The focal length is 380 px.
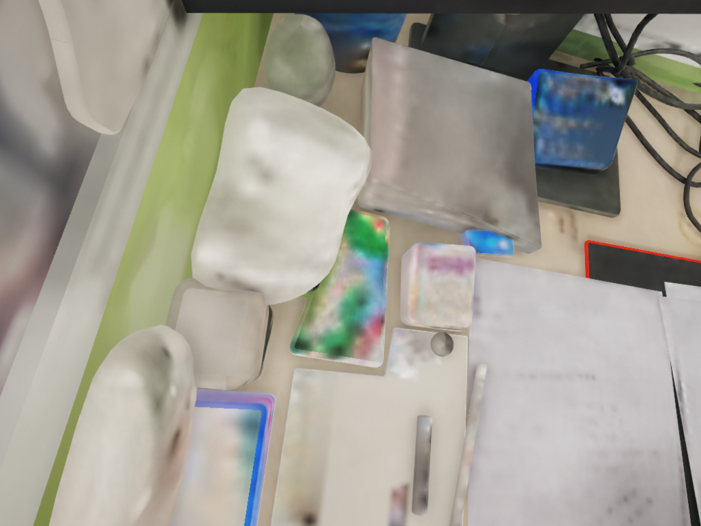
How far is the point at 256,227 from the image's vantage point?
0.22 metres

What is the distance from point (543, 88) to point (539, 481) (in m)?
0.35

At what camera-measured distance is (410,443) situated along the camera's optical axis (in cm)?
29.2

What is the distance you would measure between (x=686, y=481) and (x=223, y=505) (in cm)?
38.7

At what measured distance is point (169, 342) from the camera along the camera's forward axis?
18.7cm

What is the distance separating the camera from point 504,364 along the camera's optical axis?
1.050ft

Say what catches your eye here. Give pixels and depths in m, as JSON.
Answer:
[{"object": "grey box", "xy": [448, 109], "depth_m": 0.314}, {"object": "white lumpy block", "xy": [281, 189], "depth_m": 0.222}, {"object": "pale oval container", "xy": [292, 60], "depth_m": 0.285}, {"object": "black desk mat", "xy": [599, 260], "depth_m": 0.356}]

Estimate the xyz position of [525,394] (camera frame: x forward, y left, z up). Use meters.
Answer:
(0.316, -0.152, -0.114)

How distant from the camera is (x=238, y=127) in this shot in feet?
0.75

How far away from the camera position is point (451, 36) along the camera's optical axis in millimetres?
362

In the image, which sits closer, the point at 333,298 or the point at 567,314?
the point at 333,298

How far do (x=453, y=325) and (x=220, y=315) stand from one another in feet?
0.59

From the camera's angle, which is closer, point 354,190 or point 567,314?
point 354,190

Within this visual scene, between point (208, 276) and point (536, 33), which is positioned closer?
point (208, 276)

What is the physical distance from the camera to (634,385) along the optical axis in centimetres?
32.7

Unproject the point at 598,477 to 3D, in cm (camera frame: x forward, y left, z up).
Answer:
(30.3, -21.1, -18.2)

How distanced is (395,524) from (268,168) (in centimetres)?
26.6

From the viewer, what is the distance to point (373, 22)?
313 millimetres
